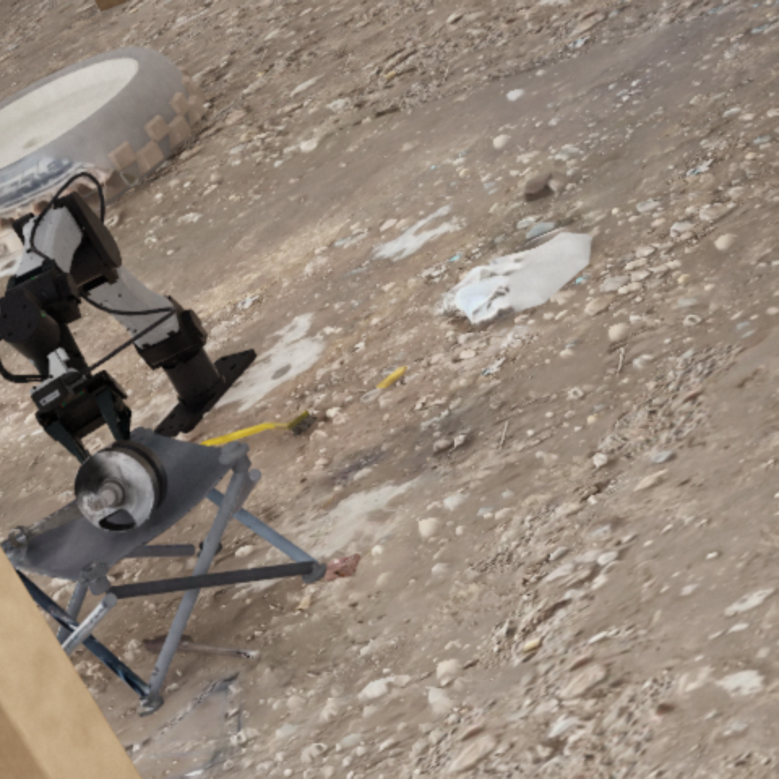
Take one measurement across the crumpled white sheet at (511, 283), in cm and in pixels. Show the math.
Real size ≈ 21.8 cm
Opposite edges: (441, 312), (590, 252)
Size in pixels = √((590 − 441)² + (312 − 252)²) = 161 px
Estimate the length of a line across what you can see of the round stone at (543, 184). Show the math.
Real size ≈ 6.6 cm
Opposite edges: (522, 195), (564, 174)
Size in pixels = √((564 − 522)² + (195 − 174)²) = 47 px
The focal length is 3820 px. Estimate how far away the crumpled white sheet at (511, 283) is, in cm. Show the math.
Depth = focal length × real size / size in pixels = 3820 × 21.8 / 161 = 517.2 cm
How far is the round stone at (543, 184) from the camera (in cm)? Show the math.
Depth = focal length × real size / size in pixels = 3820 × 6.6 / 47 = 536.4 cm
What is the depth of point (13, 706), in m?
2.60
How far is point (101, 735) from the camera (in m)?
2.67
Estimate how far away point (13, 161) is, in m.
6.44
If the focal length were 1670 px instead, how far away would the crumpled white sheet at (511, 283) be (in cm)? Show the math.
Depth = focal length × real size / size in pixels = 1670 × 21.8 / 161 = 226.1 cm
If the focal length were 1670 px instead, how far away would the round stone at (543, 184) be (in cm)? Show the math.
Depth = focal length × real size / size in pixels = 1670 × 6.6 / 47 = 234.5 cm
